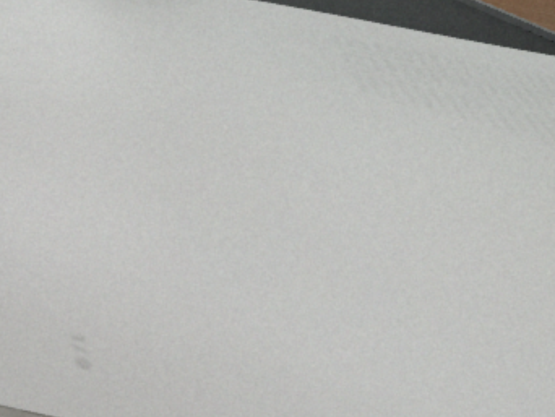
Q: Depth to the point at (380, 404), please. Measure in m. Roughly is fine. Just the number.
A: 0.17
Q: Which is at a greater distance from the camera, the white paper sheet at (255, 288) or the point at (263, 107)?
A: point at (263, 107)
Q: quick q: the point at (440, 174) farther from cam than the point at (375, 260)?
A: yes
